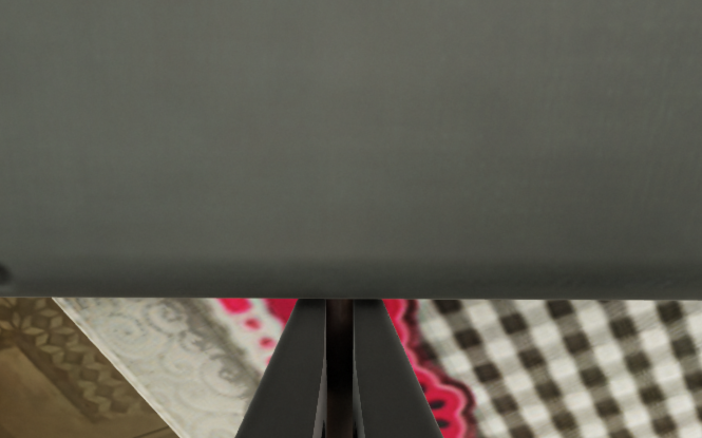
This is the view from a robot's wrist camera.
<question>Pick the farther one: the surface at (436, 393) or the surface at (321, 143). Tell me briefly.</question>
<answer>Looks like the surface at (436, 393).</answer>
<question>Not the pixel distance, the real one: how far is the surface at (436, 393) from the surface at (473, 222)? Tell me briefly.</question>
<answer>Roughly 8.6 centimeters in a straight line.</answer>
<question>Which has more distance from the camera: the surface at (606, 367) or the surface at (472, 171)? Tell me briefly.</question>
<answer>Farther: the surface at (606, 367)</answer>
